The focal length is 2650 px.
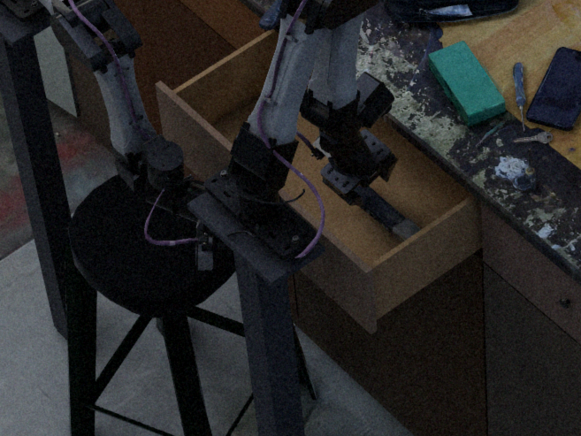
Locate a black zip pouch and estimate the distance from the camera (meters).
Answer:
(447, 0), 4.285 meters

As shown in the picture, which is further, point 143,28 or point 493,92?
point 143,28

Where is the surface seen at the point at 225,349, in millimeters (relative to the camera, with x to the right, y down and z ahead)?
(-124, 250, 5030)

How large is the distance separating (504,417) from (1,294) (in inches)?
46.11

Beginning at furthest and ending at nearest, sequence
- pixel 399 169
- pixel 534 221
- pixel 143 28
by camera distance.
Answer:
pixel 143 28
pixel 399 169
pixel 534 221

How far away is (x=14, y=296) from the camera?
5.152 meters

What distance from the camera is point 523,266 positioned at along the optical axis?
4.090 m

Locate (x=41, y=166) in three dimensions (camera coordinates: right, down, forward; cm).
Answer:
(-44.1, -9.1, 467.8)

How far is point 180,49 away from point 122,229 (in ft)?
1.383

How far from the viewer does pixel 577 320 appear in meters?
4.041

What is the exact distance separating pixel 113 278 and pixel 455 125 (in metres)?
0.664

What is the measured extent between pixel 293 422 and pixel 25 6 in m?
0.814

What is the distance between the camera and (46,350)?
16.601 feet

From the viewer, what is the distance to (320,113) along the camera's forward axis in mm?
3995

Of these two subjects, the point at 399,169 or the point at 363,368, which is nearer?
the point at 399,169

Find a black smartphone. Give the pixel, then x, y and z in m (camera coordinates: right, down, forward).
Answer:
(558, 95), at (0.421, -0.192, 4.160)

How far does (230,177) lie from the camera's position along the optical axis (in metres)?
4.051

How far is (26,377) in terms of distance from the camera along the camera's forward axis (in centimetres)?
502.2

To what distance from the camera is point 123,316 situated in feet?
16.735
